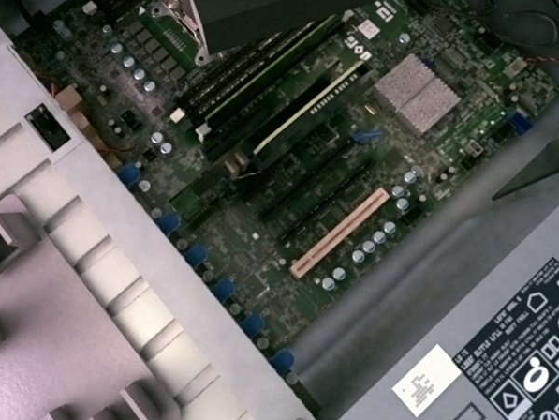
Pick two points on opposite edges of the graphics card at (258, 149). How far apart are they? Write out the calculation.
Real size ≈ 15.4 cm
Opposite edges: (178, 216), (366, 60)
Size in the image = √((366 - 178)² + (216 - 60)²) = 244 px
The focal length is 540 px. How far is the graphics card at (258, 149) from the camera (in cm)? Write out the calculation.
Depth = focal length · real size / size in the image = 540 · 15.4 / 244 = 34.1 cm
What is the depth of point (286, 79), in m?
0.417
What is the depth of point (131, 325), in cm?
39.4
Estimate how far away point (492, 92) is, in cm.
40.9
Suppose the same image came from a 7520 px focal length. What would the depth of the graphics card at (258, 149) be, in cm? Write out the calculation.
Depth = focal length · real size / size in the image = 7520 · 15.4 / 244 = 474.6 cm
